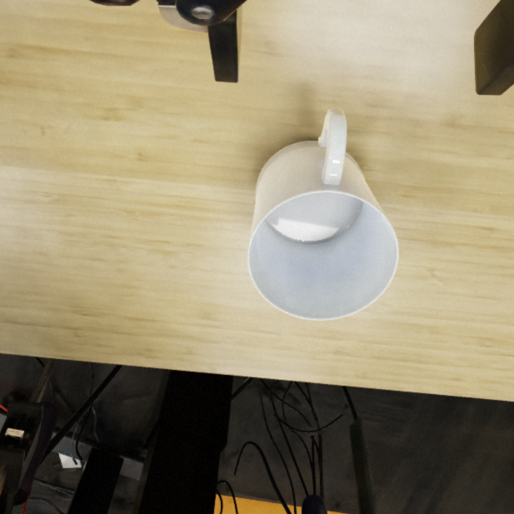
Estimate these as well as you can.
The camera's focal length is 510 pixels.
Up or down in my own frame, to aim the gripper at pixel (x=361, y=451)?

Down

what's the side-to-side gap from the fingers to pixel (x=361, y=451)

Right by 7.6 centimeters

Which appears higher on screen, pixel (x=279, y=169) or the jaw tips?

The jaw tips

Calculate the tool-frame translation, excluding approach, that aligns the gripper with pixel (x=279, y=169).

Left by 1.6 centimeters, then down by 0.3 centimeters

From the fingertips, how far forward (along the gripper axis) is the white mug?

15.3 centimeters

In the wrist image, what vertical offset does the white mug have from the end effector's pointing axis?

Down by 2.0 centimeters

